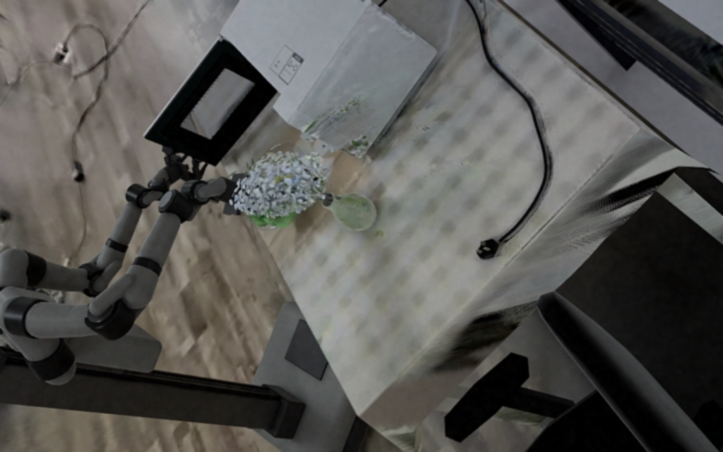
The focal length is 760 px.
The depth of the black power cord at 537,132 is 1.53 metres.
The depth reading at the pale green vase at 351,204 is 1.70 metres.
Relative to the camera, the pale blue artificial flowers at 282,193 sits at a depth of 1.61 metres.
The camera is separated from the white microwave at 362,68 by 1.66 metres.
